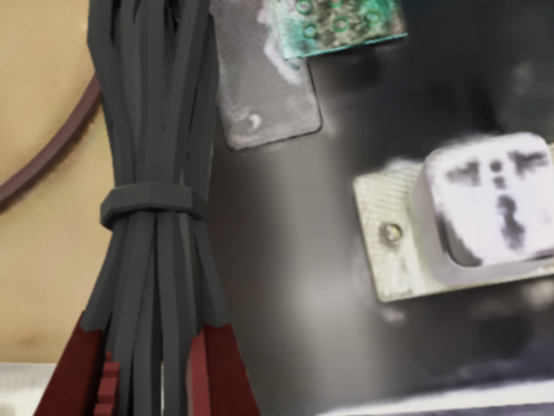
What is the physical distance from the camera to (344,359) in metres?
0.236

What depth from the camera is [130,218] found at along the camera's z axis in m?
0.094

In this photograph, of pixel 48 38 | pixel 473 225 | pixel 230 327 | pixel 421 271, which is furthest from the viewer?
pixel 48 38

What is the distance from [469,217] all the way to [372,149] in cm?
5.7

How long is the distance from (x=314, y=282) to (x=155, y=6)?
156 mm

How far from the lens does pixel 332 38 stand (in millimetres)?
267

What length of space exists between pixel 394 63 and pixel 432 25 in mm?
21

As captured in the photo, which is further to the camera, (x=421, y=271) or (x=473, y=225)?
(x=421, y=271)

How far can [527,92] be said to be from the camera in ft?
0.869

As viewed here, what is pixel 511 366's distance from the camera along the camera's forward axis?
235 mm

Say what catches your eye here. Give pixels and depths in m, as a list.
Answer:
- white plug adapter (475, 207): 0.215 m
- green circuit board (339, 10): 0.271 m

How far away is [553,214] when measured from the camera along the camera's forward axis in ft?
0.699

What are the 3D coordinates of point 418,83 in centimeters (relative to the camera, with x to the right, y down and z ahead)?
(5.2, -4.6, 26.7)

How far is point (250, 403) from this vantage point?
2.87 inches

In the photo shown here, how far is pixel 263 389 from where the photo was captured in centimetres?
23.3

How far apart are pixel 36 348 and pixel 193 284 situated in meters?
0.158

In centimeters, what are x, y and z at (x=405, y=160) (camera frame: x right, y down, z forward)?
(4.6, -1.7, 25.8)
